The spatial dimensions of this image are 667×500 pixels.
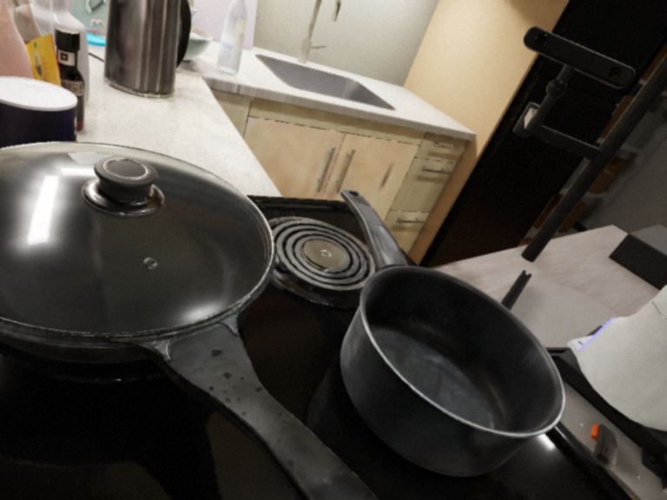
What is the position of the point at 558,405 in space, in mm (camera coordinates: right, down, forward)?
(185, 128, 333)

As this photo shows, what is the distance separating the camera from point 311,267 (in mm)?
499

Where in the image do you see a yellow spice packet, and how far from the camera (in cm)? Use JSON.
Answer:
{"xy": [46, 51], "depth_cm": 55.9}

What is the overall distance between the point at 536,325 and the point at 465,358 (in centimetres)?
36.8

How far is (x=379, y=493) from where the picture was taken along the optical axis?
30.8 cm

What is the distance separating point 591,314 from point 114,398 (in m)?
0.907

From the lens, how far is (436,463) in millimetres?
317

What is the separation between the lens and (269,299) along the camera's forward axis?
44.4cm

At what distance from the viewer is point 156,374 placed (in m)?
0.322

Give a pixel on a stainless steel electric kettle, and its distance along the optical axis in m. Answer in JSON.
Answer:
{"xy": [135, 49], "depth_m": 0.857}

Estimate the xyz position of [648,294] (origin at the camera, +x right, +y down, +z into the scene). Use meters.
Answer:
(0.838, 0.119, 1.076)

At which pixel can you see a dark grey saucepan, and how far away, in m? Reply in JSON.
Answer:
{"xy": [406, 358], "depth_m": 0.435}

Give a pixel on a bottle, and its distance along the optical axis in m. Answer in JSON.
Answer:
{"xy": [234, 29], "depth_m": 1.244}

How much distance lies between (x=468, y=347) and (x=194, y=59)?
1275 millimetres

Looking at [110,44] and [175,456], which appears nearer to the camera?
[175,456]

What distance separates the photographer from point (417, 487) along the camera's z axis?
1.059 feet

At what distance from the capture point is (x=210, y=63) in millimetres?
1338

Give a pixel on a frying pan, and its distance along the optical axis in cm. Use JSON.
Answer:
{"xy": [229, 374], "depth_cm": 26.3}

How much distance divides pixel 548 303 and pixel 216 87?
1.090 meters

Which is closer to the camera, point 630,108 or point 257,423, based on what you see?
point 257,423

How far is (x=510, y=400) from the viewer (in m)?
0.410

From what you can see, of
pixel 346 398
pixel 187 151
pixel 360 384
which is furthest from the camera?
pixel 187 151
